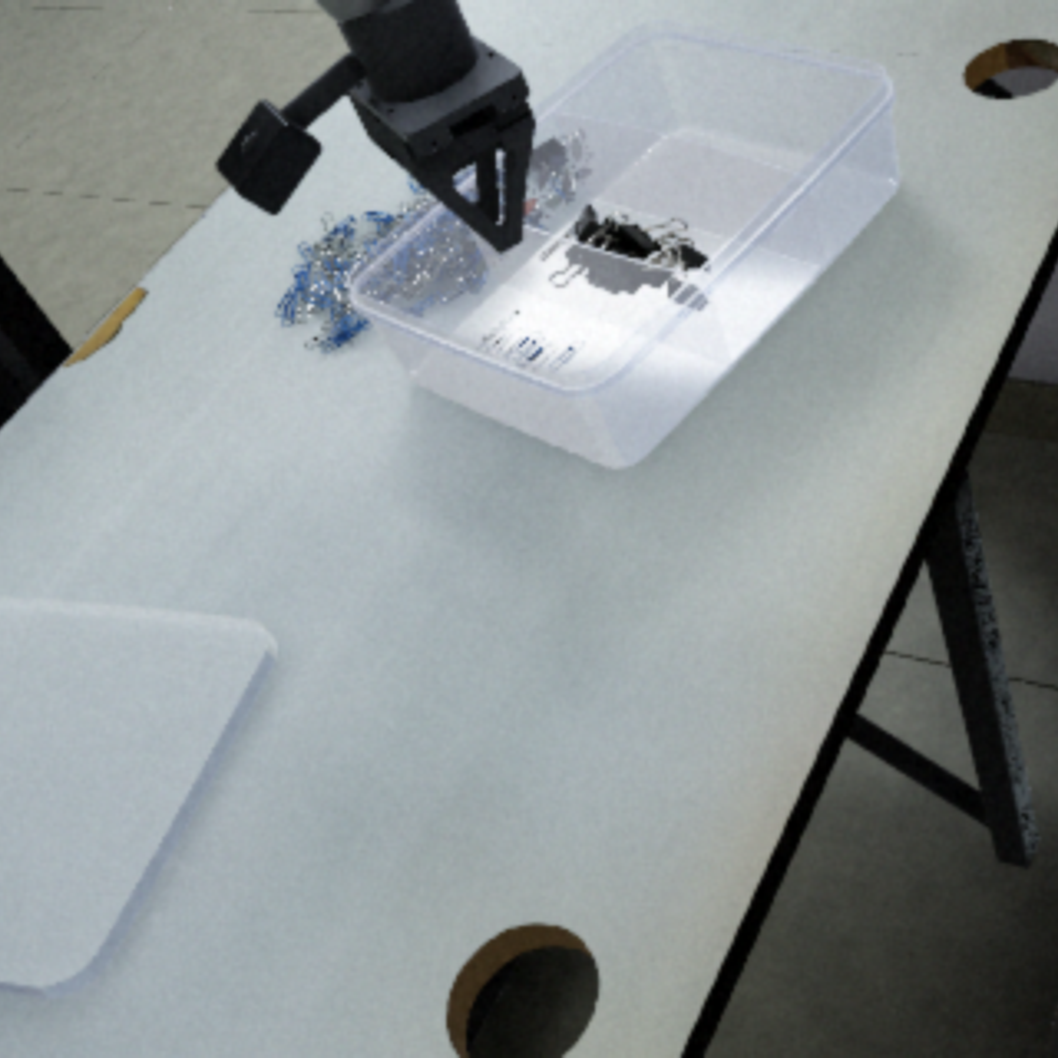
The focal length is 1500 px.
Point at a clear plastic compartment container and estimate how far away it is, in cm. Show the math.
Location: (762, 170)
Edge pixels: (458, 402), (811, 49)
Apparent span = √((811 - 458)² + (402 - 49)²) = 499 px
True span ≈ 29.6 cm
Distance from the camera = focal length × true span / apparent span = 1500 × 29.6 / 499 = 89.0 cm
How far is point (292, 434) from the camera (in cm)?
87.3
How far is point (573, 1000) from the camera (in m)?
1.426
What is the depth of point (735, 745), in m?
0.654
